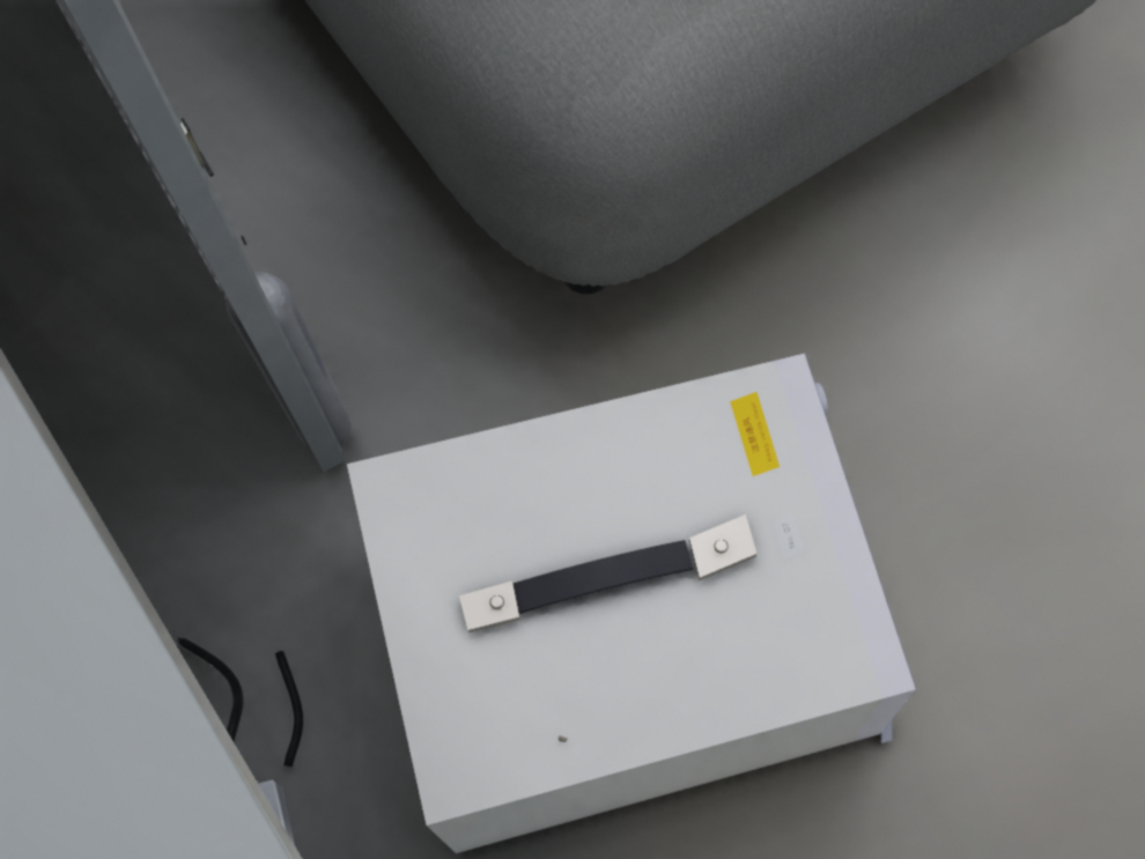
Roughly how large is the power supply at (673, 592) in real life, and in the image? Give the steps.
Physical size ~ 31.9 cm
Edges: (390, 661), (868, 545)
Size in the image = sqrt((868 - 390)**2 + (661 - 545)**2) = 492 px
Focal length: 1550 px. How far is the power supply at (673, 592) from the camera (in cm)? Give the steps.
Distance from the camera = focal length * physical size / size in the image = 1550 * 31.9 / 492 = 100.5 cm
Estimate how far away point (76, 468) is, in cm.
119.7
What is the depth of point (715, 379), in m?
1.067
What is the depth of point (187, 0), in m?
1.348
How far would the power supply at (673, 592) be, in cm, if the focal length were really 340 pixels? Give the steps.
Distance from the camera = focal length * physical size / size in the image = 340 * 31.9 / 492 = 22.0 cm
